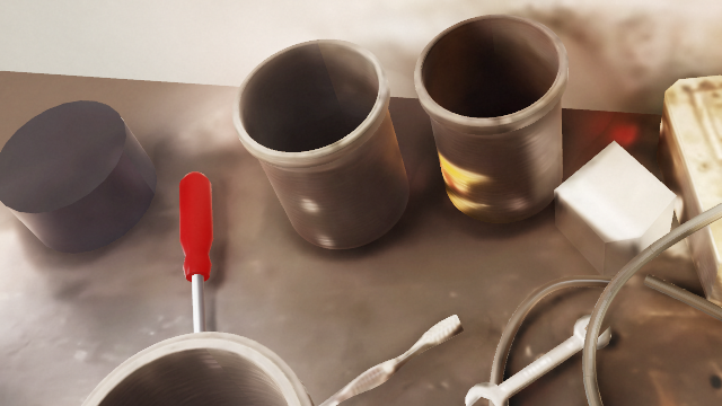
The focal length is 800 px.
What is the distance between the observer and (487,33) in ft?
1.836

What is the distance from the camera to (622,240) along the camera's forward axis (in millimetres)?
516

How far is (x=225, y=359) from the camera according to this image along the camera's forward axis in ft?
1.252

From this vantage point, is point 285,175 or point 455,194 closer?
point 285,175

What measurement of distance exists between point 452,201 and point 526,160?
0.290 feet

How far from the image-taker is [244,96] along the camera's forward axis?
56.1 centimetres

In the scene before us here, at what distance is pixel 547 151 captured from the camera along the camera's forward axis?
546 millimetres

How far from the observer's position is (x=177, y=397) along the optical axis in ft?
1.339

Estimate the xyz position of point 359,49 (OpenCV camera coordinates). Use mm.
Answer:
(-1, -108, 561)

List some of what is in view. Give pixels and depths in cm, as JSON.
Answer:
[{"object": "dark open cylinder", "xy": [500, 68], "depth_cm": 58.7}, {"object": "small white box", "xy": [622, 195], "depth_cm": 53.4}, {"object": "silver open end spanner", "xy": [496, 397], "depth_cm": 50.9}, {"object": "grey cord", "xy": [619, 276], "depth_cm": 51.5}, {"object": "short dark cylinder", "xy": [65, 152], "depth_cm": 65.0}]

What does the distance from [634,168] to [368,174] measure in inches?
7.12

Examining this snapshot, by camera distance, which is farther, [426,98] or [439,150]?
[439,150]

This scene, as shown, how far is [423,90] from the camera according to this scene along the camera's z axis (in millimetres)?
525

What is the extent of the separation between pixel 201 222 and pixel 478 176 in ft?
0.727

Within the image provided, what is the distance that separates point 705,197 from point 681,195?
0.043 m

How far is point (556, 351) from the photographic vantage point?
0.522m

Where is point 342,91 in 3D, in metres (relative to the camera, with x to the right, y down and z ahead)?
(-0.014, -0.085, 0.611)

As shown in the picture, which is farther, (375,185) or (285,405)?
(375,185)
